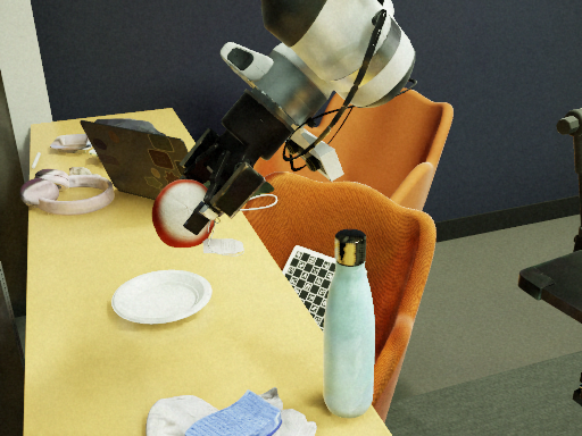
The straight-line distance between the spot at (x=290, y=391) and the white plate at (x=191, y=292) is 32 cm.
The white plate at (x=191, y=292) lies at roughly 118 cm from the camera.
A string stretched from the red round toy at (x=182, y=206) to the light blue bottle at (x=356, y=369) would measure 31 cm.
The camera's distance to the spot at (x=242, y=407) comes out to 85 cm.
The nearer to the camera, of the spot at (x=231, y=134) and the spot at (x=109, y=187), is the spot at (x=231, y=134).
